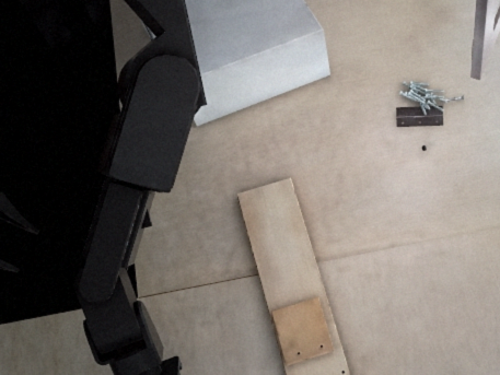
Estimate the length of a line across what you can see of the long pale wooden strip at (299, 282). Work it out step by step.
Actual size ≈ 8.3 cm
Endpoints: (263, 293), (320, 276)
Size in pixels = √((320 − 263)² + (293 − 276)²) = 59 px
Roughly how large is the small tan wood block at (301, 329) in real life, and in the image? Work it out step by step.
Actual size ≈ 8.0 cm
Endpoints: (294, 304), (310, 358)
Size in pixels = √((310 − 294)² + (358 − 304)²) = 56 px
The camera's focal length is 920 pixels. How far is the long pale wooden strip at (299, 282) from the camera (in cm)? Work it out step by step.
Depth = focal length × actual size ÷ size in pixels = 920 × 8.3 ÷ 59 = 129.4 cm
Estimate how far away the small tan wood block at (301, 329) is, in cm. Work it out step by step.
Depth = focal length × actual size ÷ size in pixels = 920 × 8.0 ÷ 56 = 131.4 cm
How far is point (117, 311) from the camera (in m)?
1.144
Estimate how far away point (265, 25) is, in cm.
135.3
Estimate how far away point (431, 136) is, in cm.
140.1
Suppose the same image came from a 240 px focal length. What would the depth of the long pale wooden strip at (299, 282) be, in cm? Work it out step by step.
Depth = focal length × actual size ÷ size in pixels = 240 × 8.3 ÷ 59 = 33.8 cm
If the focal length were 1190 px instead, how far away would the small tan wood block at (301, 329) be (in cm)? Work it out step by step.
Depth = focal length × actual size ÷ size in pixels = 1190 × 8.0 ÷ 56 = 170.0 cm
